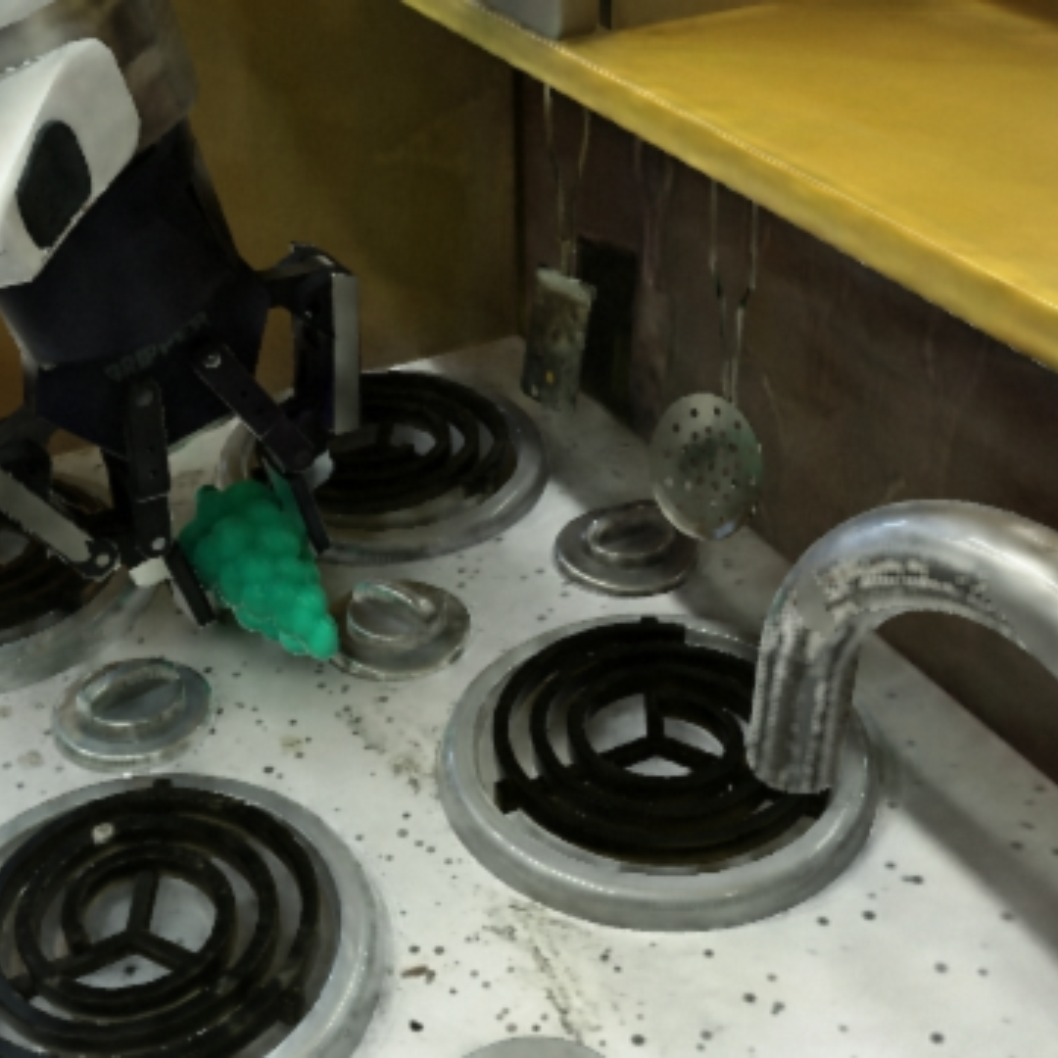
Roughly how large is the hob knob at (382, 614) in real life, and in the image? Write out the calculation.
Real size ≈ 3.5 cm
Edge pixels: (347, 614), (446, 614)
Apparent size = 446 - 347 = 99 px
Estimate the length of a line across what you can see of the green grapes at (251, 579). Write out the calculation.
Real size ≈ 3.6 cm
Edge pixels: (217, 599), (308, 548)
Apparent size = √((308 - 217)² + (599 - 548)²) = 104 px
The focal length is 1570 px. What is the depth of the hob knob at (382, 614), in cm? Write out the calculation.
Depth = focal length × real size / apparent size = 1570 × 3.5 / 99 = 55.5 cm
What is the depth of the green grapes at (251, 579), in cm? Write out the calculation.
Depth = focal length × real size / apparent size = 1570 × 3.6 / 104 = 54.3 cm
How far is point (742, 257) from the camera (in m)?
0.55
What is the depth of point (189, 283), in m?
0.46
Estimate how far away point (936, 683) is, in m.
0.52
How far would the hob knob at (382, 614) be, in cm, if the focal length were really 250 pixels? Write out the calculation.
Depth = focal length × real size / apparent size = 250 × 3.5 / 99 = 8.8 cm
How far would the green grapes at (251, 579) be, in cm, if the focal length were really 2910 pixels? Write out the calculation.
Depth = focal length × real size / apparent size = 2910 × 3.6 / 104 = 100.7 cm
